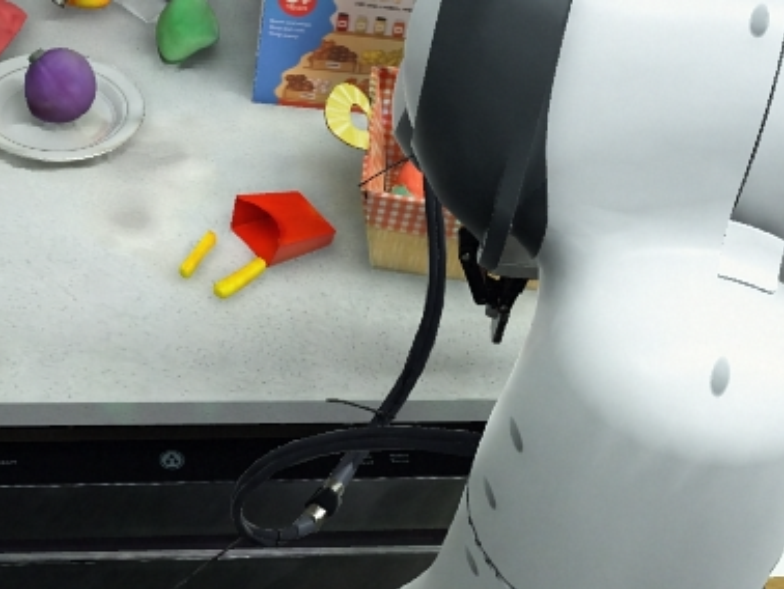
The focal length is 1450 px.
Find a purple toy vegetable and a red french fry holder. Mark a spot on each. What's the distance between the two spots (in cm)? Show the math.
Purple toy vegetable: at (63, 79), depth ≈ 127.6 cm
Red french fry holder: at (274, 222), depth ≈ 126.7 cm
Gap across the image ≈ 22.6 cm
Depth gap = 127.6 - 126.7 = 0.9 cm
Distance = √(gap across the image² + depth gap²) = √(22.6² + 0.9²) = 22.6 cm
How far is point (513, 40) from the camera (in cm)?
43.2
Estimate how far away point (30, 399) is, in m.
1.102
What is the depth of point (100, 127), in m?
1.325
